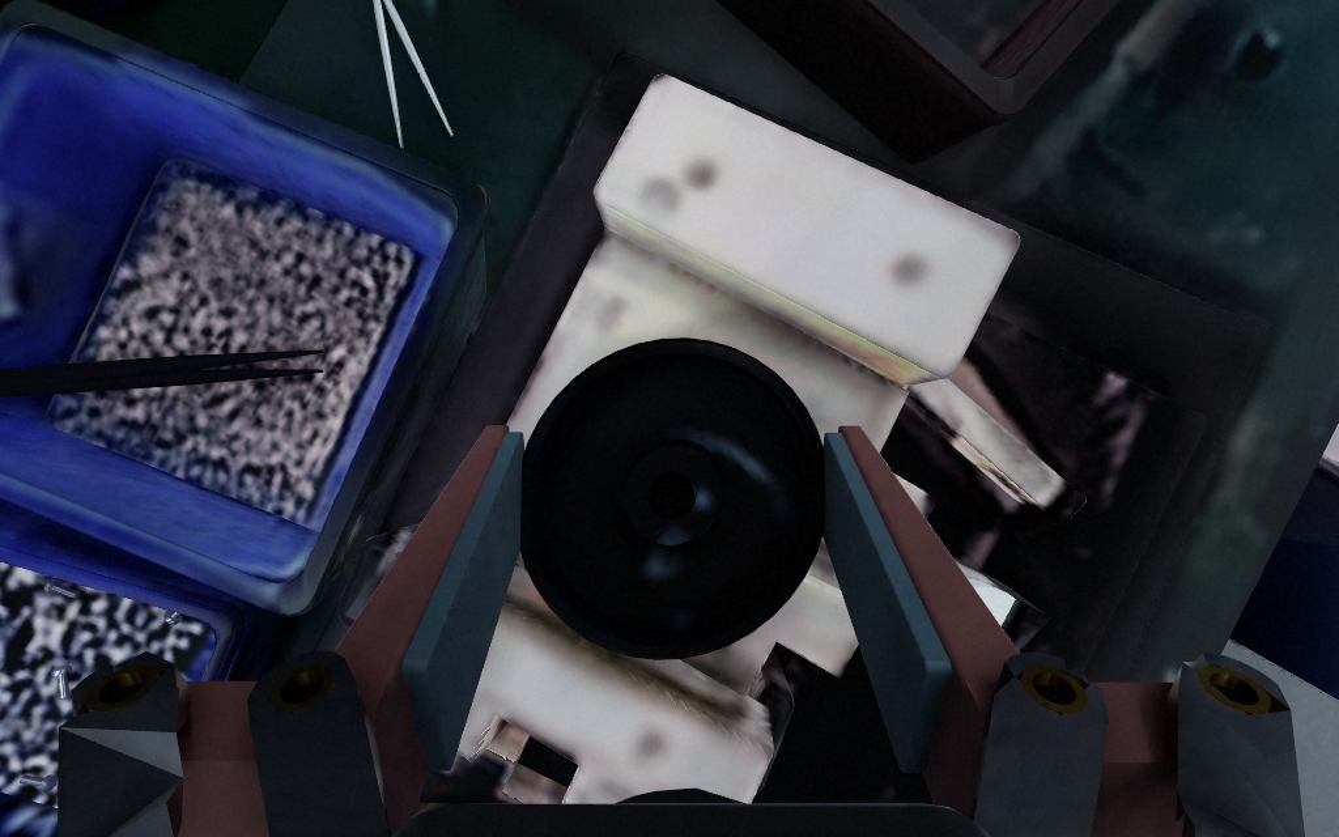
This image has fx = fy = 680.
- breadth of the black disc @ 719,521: 0.059 metres
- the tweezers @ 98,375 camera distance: 0.207 metres
